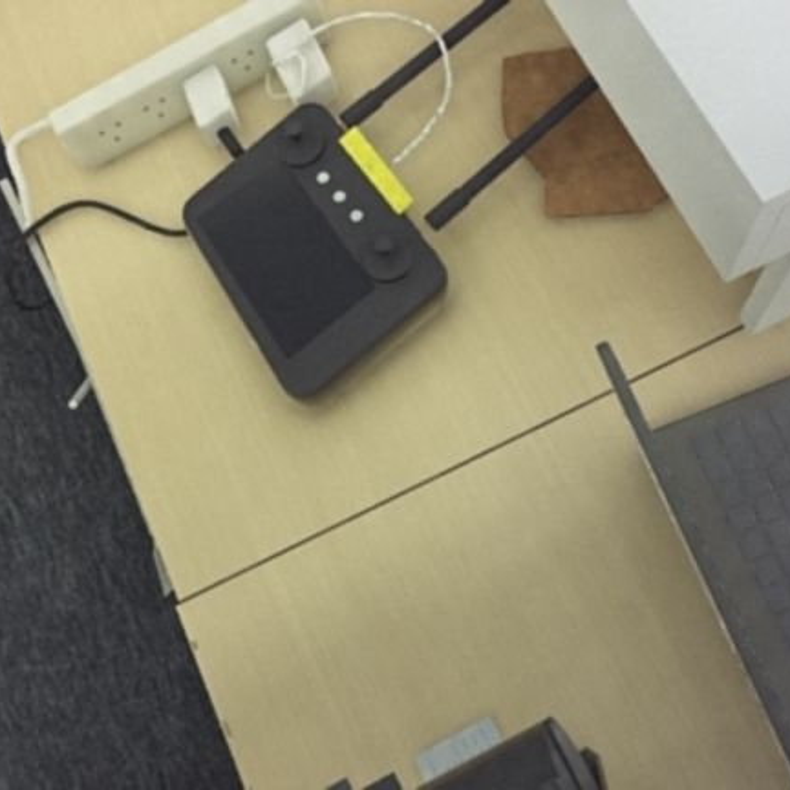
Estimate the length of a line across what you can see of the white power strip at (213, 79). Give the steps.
Actual span ≈ 22.2 cm
Endpoints: (58, 137), (328, 38)
Span in the image = √((328 - 58)² + (137 - 38)²) = 288 px
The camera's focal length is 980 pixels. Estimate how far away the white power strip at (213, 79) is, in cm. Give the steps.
Depth = focal length · actual span / span in the image = 980 · 22.2 / 288 = 75.5 cm
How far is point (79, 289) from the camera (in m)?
0.739
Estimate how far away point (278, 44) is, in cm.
73.2
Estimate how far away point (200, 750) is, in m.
1.320
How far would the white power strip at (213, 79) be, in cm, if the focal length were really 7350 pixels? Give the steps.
Depth = focal length · actual span / span in the image = 7350 · 22.2 / 288 = 566.6 cm
